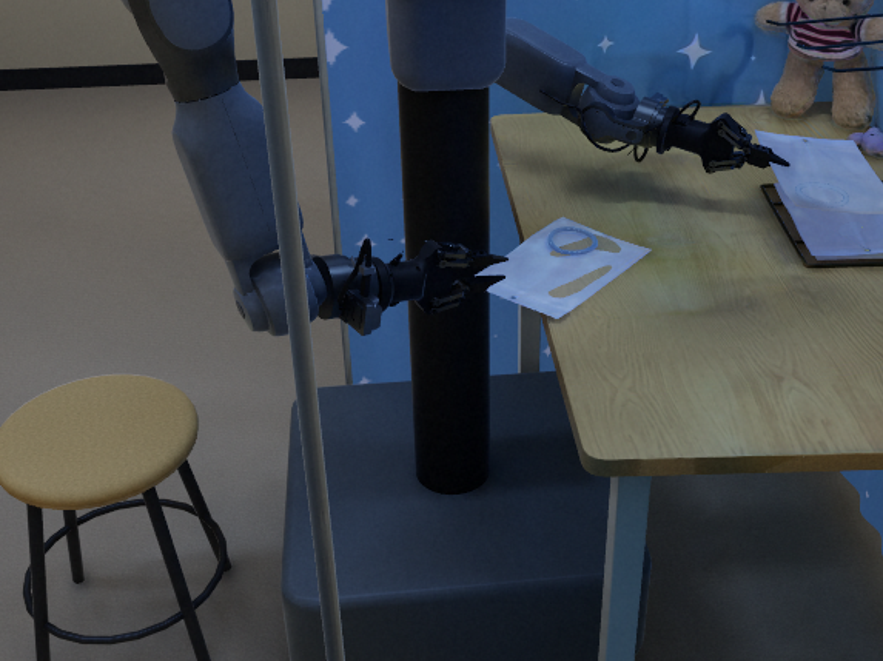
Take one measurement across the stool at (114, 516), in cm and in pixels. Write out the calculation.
Real span: about 42.6 cm
Edge pixels: (87, 377), (138, 639)
Apparent span = sqrt((138 - 87)^2 + (639 - 377)^2) = 267 px
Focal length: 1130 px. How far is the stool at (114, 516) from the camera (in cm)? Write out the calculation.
Distance from the camera = focal length * real span / apparent span = 1130 * 42.6 / 267 = 180.3 cm
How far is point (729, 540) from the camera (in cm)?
216.9
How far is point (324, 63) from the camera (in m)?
2.031
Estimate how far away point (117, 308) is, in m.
2.884
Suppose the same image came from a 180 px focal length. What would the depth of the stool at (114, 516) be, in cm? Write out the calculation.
Distance from the camera = focal length * real span / apparent span = 180 * 42.6 / 267 = 28.7 cm
